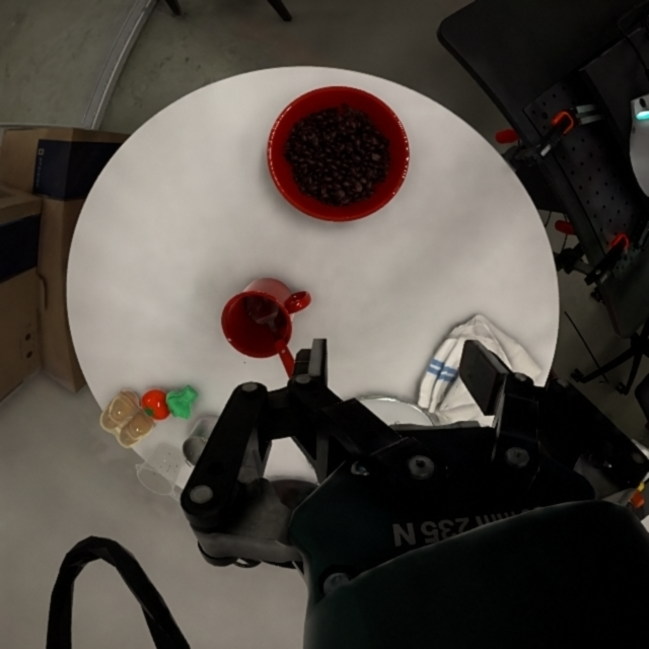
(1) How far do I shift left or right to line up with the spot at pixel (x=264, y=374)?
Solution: Looks like 138mm left.
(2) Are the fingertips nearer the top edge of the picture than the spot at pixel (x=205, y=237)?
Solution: No.
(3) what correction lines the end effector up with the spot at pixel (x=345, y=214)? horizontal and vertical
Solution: It needs 14mm left and 53mm up.
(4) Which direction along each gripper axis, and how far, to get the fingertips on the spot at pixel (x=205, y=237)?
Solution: Roughly 210mm left, 22mm up and 311mm forward.
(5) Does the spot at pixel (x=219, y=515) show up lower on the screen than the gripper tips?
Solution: Yes.
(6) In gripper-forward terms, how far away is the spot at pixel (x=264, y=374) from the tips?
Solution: About 315mm.
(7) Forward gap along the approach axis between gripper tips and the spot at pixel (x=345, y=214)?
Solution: Around 251mm forward.
